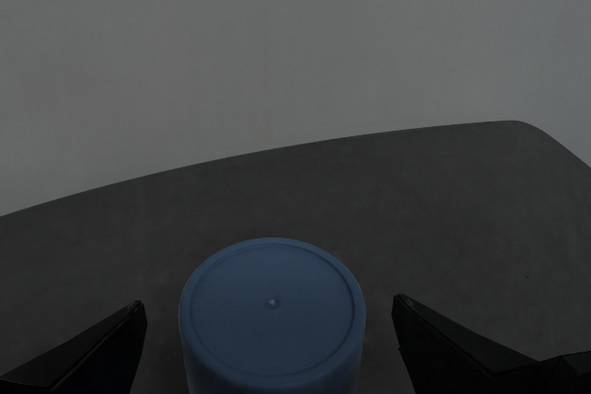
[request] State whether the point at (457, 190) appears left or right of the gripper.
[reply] right
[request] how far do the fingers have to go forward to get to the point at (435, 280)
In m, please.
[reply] ~0.153 meters
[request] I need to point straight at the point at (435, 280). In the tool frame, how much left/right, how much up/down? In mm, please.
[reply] 149 millimeters to the right, 75 millimeters down
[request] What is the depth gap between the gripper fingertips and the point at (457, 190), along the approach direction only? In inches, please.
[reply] ~10.9 inches
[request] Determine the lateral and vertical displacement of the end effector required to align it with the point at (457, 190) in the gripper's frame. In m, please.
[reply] 0.230 meters to the right, 0.024 meters down
